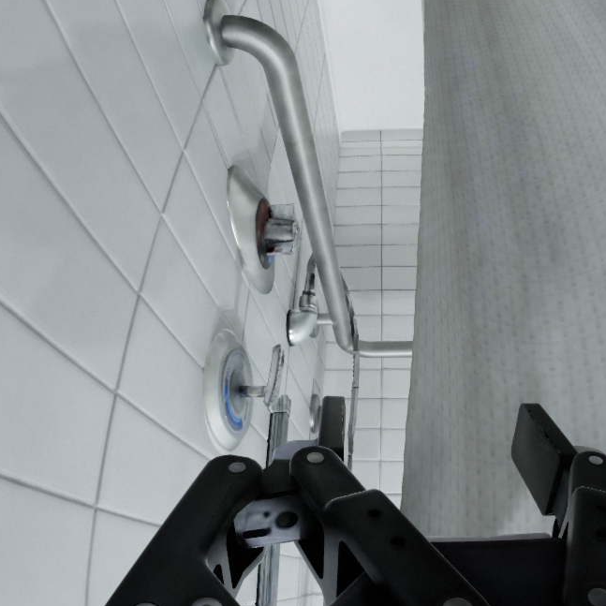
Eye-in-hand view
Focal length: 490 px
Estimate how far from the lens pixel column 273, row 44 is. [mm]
484
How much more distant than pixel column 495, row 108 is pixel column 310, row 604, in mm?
552
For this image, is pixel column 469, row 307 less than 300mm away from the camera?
yes
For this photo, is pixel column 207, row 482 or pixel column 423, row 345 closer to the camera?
pixel column 207, row 482
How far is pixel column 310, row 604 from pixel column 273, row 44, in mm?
977
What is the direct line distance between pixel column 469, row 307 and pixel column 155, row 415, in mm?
240
